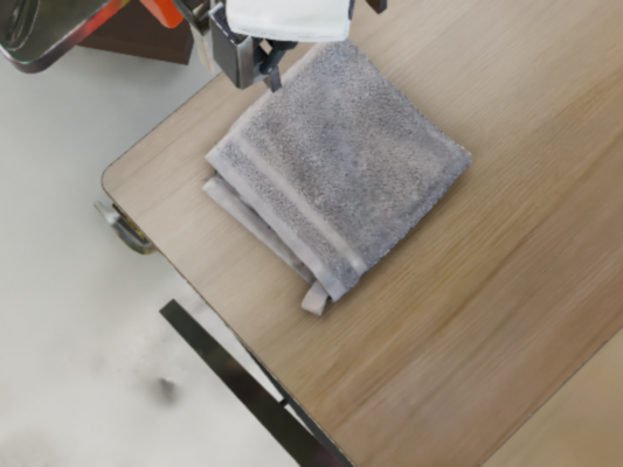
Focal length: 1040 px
### please estimate depth for the gray towel at (332, 201)
870 mm

### Would you say point (35, 104) is behind point (290, 111), depth-wise, from the camera's view?
yes

### Where along the depth axis is point (75, 238), counting from the camera?
1642 mm

### So which is further, point (535, 441) or point (548, 6)?
point (548, 6)

### Camera-to-point (540, 89) range?
922 mm

### Guess how far point (25, 264) is from the lens.
1632 mm

